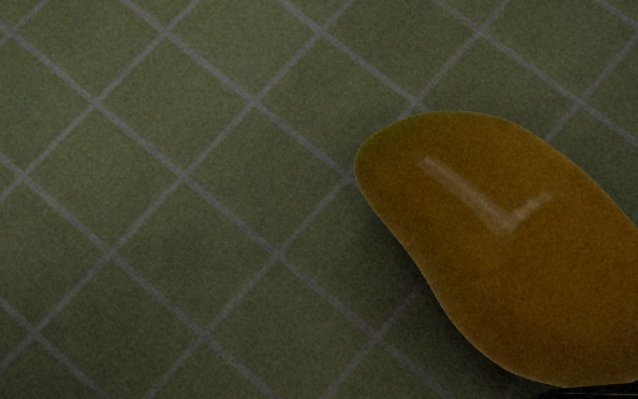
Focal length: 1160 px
Find the distance between point (430, 1) and point (398, 188).
A) 4.1 inches
B) 8.0 inches
A)

need distance point (274, 223) to point (390, 197)
A) 2.3 inches
B) 3.2 inches
A)

i need the depth for point (274, 223)
A) 32.5 inches
B) 16.8 inches
B)

what depth is point (430, 1) at
A) 12.0 inches
B) 26.6 inches
C) 17.8 inches
C)

Which of point (390, 197) or point (302, 72) is the shorter distance from the camera?
A) point (390, 197)
B) point (302, 72)
A)

i need the depth for point (18, 353)
A) 26.3 inches
B) 16.4 inches
C) 10.3 inches
B)

How much distance separates the camera from point (398, 188)?
A) 10.4 inches
B) 15.1 inches
C) 7.2 inches
B)

Quick one: depth of point (410, 26)?
A) 17.7 inches
B) 4.2 inches
C) 8.6 inches
D) 36.5 inches
A)

